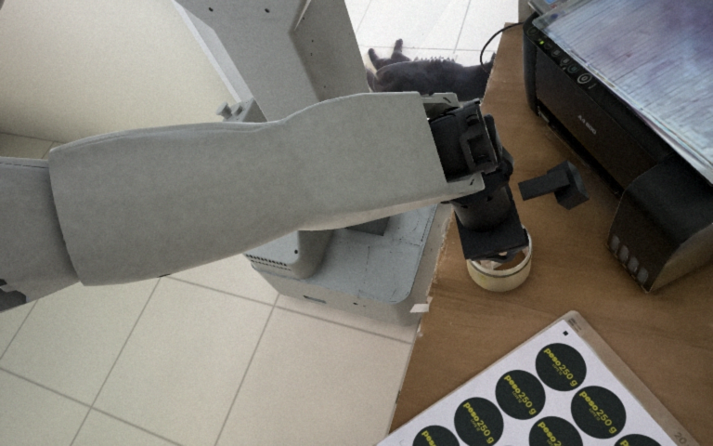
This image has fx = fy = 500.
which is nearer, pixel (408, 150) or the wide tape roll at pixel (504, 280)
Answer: pixel (408, 150)
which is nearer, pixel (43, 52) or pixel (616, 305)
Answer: pixel (616, 305)
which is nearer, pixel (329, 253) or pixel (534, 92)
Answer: pixel (534, 92)
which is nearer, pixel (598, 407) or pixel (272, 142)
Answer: pixel (272, 142)
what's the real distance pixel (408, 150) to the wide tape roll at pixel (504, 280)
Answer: 35.0cm
